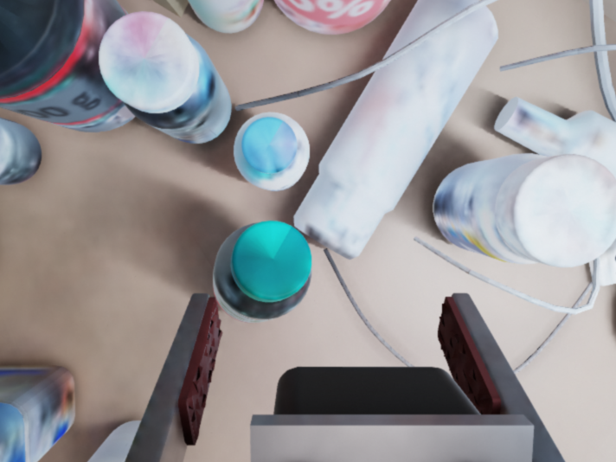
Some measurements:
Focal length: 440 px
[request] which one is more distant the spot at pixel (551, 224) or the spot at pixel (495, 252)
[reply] Farther: the spot at pixel (495, 252)
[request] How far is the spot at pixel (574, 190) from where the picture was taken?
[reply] Close to 197 millimetres.
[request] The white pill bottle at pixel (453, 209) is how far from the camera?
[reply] Approximately 258 millimetres.
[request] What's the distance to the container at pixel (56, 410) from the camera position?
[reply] It's 278 millimetres away.
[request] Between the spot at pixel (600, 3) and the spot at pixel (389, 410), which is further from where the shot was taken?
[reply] That's the spot at pixel (600, 3).
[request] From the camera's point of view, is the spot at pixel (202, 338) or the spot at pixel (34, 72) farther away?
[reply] The spot at pixel (34, 72) is the farther one.
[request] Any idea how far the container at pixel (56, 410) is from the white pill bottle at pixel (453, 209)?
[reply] 279 millimetres
